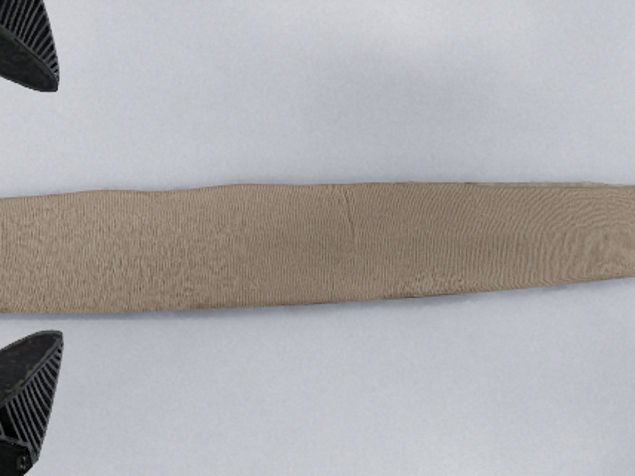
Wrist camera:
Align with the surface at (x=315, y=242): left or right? right
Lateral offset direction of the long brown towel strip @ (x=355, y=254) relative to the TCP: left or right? right
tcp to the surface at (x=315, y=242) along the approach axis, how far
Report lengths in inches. 6.4 in
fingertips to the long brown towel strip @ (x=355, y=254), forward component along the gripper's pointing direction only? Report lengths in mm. 167 mm
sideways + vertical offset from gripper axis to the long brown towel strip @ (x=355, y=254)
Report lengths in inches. right: 5.0 in and down: 1.3 in
